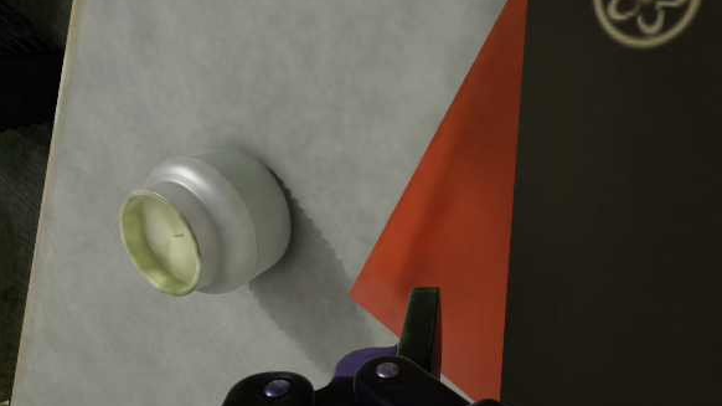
Input: Is the candle jar @ x=227, y=242 positioned less than 39 cm from the arm's fingertips? True or false?
Output: True.
Input: Which is closer to the manipulator's fingertips, the spot at pixel x=543, y=169 or the spot at pixel x=413, y=220?
Output: The spot at pixel x=543, y=169.
